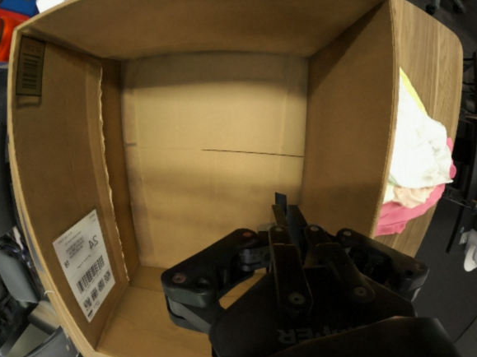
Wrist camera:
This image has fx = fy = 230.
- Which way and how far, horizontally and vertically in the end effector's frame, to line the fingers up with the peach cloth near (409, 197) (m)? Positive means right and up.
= 0.285, -0.048
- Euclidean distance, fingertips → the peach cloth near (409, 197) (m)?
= 0.333
